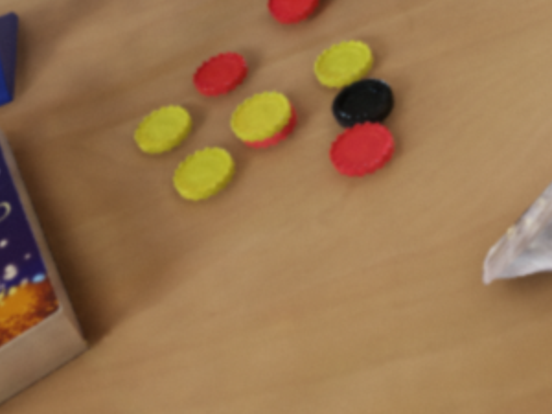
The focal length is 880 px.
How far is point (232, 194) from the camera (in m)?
0.435
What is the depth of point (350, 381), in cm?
34.6
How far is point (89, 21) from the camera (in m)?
0.584
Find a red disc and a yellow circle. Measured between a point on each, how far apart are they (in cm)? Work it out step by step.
Red disc: at (230, 65), depth ≈ 49.8 cm
Yellow circle: at (251, 115), depth ≈ 45.5 cm
Difference in the image plane ≈ 3.9 cm
Depth difference = 49.8 - 45.5 = 4.3 cm
Total distance = sqrt(difference in the image plane^2 + depth difference^2) = sqrt(3.9^2 + 4.3^2) = 5.8 cm
